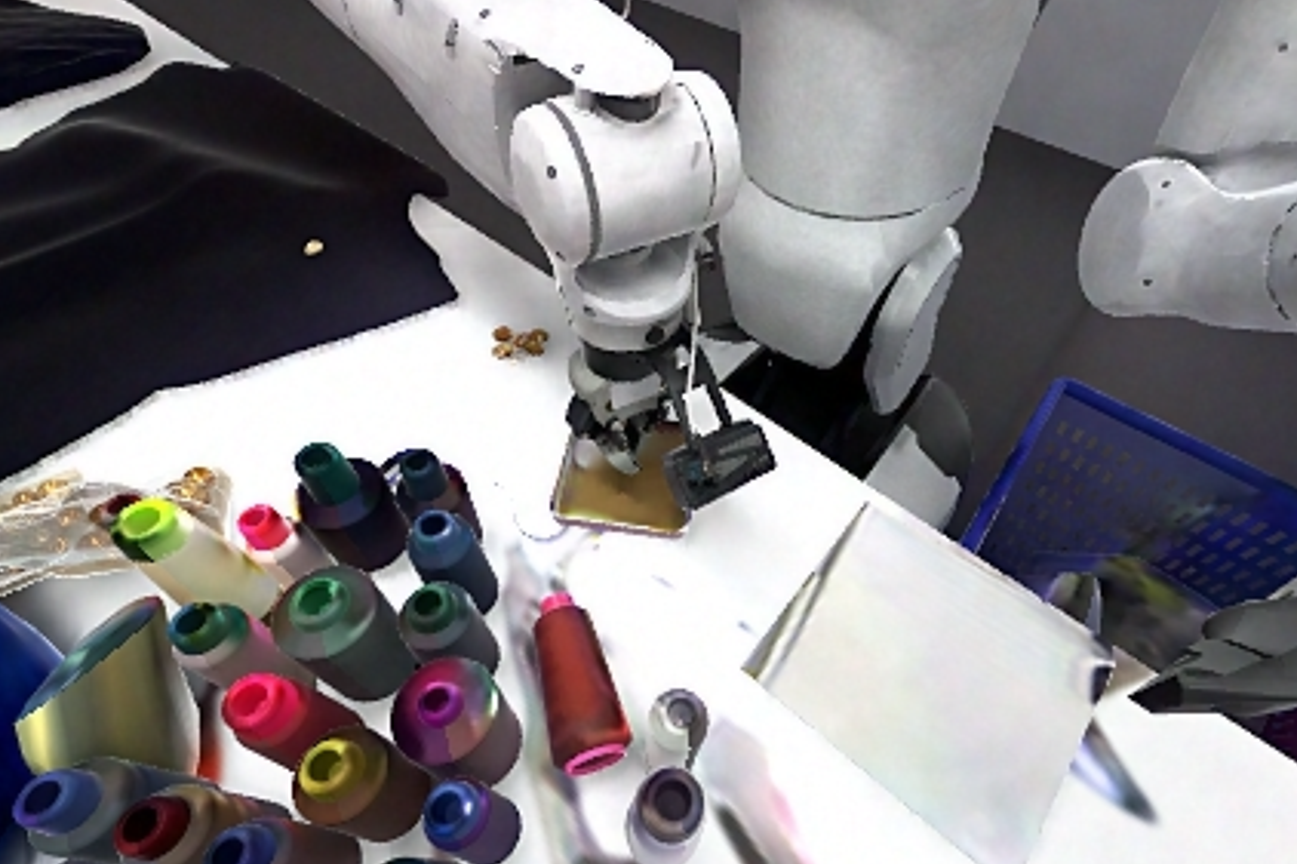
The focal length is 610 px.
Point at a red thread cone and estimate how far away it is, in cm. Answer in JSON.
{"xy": [579, 721], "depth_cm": 36.4}
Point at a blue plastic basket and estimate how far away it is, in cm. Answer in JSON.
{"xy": [1255, 499], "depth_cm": 98.8}
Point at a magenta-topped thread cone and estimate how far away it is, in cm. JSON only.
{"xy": [441, 699], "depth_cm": 32.4}
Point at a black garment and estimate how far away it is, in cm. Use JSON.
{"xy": [290, 225], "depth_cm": 67.6}
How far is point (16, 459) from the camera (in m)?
0.498
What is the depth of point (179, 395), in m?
0.558
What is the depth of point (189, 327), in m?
0.592
